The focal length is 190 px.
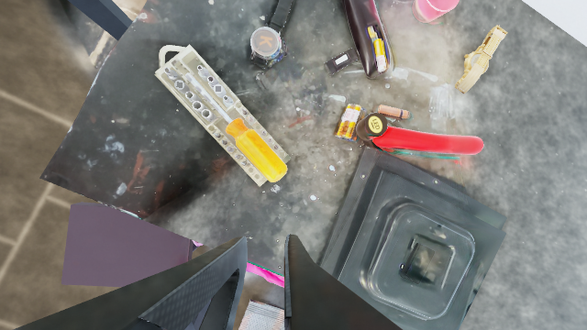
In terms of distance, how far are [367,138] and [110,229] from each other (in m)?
0.665

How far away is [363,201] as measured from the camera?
0.290 metres

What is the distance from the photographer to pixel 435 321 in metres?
0.284

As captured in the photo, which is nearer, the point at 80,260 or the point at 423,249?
the point at 423,249

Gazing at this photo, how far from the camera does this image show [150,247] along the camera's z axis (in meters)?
0.519

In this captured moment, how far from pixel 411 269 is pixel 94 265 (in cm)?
73.6

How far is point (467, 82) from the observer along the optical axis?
0.954ft

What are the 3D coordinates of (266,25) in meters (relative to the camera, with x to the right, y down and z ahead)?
(-0.038, -0.196, 0.269)

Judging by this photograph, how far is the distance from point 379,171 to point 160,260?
598 mm

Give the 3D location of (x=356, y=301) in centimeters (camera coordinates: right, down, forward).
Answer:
(1.2, 2.5, 3.5)

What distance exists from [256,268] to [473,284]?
379 mm

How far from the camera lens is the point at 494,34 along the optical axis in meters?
0.286

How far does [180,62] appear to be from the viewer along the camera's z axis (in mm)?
239

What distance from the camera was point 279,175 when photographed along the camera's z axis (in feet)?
0.761

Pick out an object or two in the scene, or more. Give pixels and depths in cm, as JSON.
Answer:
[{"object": "black strap watch", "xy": [269, 48], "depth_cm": 26.6}, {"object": "gold wristwatch", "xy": [481, 63], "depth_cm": 28.7}, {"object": "orange screwdriver", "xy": [266, 161], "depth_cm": 22.9}, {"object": "dark rectangular strip", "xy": [346, 60], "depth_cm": 28.8}, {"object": "dark elongated battery holder", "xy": [356, 11], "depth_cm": 27.1}]

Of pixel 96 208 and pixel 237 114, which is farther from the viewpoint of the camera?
pixel 96 208

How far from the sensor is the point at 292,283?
4.2cm

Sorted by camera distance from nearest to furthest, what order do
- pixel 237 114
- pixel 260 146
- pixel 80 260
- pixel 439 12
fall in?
1. pixel 260 146
2. pixel 237 114
3. pixel 439 12
4. pixel 80 260
